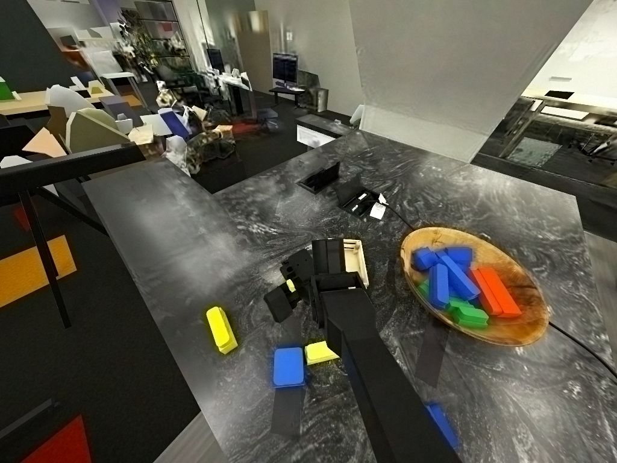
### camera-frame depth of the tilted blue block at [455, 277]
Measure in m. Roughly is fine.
About 0.52 metres.

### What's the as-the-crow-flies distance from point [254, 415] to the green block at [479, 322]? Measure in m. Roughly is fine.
approx 0.57 metres

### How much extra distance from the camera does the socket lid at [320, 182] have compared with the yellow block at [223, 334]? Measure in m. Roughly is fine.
My estimate is 0.48 metres.

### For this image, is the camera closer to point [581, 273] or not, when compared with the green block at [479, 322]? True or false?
False

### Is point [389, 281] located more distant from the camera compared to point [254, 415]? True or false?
True

